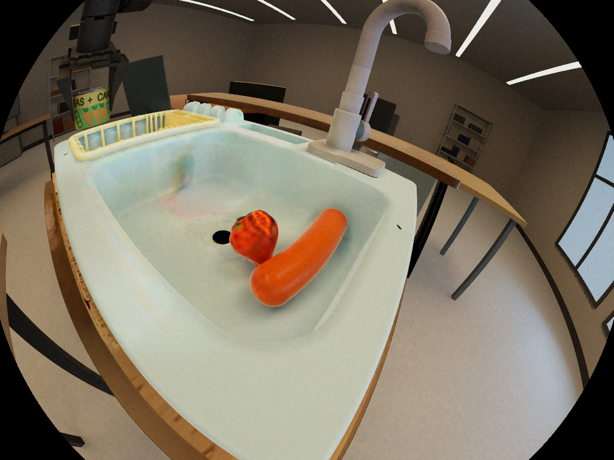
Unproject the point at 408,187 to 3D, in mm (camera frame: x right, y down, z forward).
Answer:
(100, -43, 200)

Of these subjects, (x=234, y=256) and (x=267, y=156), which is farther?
(x=267, y=156)

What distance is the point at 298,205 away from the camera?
220 millimetres

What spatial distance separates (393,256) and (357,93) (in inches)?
6.44

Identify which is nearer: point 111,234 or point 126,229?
point 111,234

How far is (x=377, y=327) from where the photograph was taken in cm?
7.0

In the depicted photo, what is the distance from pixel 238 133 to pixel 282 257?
16.5cm

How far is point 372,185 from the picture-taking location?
0.577ft

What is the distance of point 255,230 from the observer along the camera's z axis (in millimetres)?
134

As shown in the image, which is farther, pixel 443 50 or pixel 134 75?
pixel 134 75

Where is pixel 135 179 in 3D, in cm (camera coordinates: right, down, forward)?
(-16.3, -4.8, 16.2)

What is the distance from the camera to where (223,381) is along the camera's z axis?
0.045 meters

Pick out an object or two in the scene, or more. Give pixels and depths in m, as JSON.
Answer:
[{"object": "yellow dish rack", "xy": [193, 120], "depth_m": 0.230}, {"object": "orange toy", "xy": [264, 282], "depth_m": 0.116}, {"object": "gray faucet", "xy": [440, 35], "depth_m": 0.093}]

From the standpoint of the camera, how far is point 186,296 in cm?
12.1

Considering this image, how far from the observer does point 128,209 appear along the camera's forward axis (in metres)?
0.165

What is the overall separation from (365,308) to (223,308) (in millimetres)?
88

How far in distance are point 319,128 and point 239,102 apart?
7.43 inches

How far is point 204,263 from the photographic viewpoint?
147 mm
